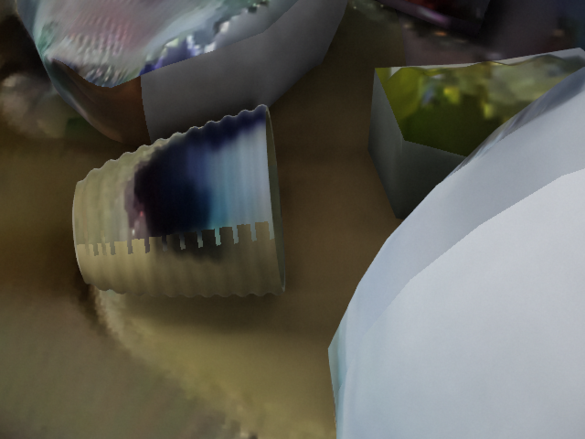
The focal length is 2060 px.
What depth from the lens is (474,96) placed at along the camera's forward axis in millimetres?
964

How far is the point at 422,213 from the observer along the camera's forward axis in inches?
31.63

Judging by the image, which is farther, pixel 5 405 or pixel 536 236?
pixel 5 405

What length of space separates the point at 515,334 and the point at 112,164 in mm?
308

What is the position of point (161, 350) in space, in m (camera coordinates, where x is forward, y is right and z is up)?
(0.972, -0.062, -0.062)

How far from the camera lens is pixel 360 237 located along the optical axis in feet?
3.317

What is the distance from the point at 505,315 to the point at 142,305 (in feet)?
0.999

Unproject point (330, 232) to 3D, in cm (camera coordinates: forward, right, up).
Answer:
(101.2, 1.9, -0.7)

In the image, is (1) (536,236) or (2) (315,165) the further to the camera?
(2) (315,165)

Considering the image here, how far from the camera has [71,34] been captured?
101.4 centimetres

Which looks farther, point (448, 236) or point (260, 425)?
point (260, 425)

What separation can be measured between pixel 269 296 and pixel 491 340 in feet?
0.890

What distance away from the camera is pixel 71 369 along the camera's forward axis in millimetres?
965

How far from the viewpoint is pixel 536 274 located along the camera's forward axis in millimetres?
701

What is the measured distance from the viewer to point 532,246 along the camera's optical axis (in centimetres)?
70.0

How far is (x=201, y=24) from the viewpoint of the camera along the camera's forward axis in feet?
3.174

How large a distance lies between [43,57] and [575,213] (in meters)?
0.423

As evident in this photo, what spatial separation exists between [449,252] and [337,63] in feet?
1.063

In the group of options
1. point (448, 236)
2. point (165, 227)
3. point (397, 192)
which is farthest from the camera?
point (397, 192)

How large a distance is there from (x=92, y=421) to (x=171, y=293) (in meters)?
0.069

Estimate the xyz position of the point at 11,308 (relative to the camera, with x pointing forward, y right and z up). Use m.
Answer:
(0.984, -0.134, -0.043)

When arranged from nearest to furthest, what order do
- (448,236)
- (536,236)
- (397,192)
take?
(536,236) < (448,236) < (397,192)

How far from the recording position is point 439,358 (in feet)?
2.515
